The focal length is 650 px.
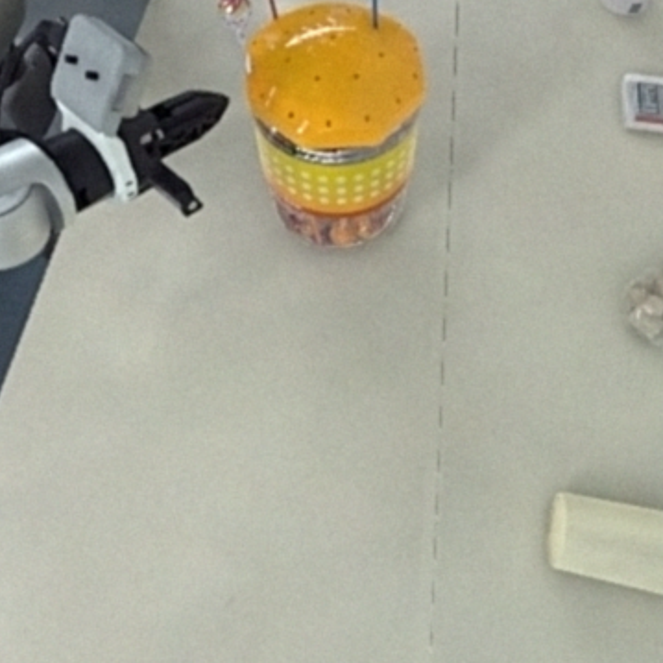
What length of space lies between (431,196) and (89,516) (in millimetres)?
447

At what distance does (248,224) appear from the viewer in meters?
0.679

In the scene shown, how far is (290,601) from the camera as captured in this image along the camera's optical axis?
53.8 centimetres

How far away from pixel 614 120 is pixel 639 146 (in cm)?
4.4

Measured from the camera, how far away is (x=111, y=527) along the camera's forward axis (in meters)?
0.565

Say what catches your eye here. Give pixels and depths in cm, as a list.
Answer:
- jar (316, 181): 53.8 cm

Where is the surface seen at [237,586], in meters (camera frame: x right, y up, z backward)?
(-0.073, -0.200, -0.544)

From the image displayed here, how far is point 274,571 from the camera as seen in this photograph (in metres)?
0.547

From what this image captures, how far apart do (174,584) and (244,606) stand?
0.060 meters

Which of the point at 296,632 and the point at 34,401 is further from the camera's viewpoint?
the point at 34,401

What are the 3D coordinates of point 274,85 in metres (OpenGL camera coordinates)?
(-0.043, 0.190, -0.483)

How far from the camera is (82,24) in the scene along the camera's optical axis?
1.191ft

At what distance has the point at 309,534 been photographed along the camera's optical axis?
557 millimetres

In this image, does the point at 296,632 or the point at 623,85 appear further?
the point at 623,85

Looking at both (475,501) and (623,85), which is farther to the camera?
(623,85)

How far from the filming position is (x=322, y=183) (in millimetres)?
539

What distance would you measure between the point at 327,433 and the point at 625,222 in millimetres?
384

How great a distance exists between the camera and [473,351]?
61.5 cm
